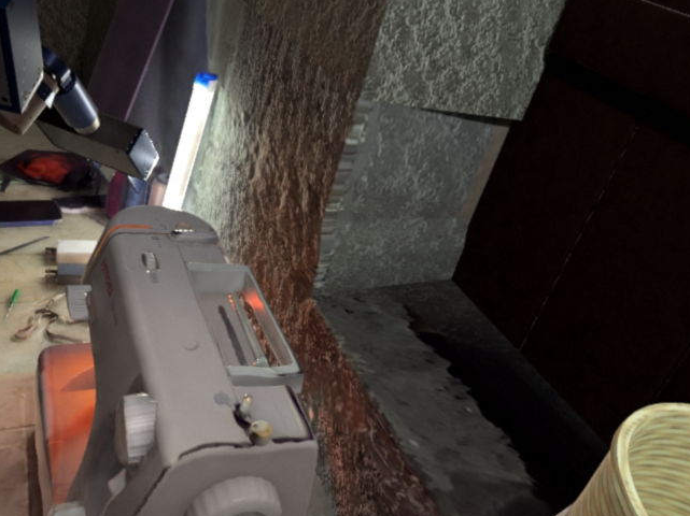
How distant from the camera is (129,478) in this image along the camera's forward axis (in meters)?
0.446

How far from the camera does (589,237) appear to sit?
2.142 ft

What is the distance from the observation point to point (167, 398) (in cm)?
44.7

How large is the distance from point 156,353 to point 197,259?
0.138 metres

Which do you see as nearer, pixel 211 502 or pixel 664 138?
pixel 211 502

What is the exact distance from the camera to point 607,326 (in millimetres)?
636

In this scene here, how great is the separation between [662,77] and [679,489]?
336mm

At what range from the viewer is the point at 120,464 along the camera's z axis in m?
0.469

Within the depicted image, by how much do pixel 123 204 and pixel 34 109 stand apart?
36.8cm

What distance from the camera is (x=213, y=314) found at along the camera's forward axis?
0.583 meters

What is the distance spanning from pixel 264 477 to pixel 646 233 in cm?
40.0

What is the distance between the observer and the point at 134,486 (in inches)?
16.78

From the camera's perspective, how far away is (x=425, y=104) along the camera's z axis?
66.1 cm

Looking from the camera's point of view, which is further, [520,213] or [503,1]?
[520,213]

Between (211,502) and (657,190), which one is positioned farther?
(657,190)

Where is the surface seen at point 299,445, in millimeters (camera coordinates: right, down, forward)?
(-31, 129, 447)

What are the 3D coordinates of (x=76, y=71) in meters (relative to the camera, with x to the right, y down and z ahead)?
(-0.882, -0.615, 2.121)
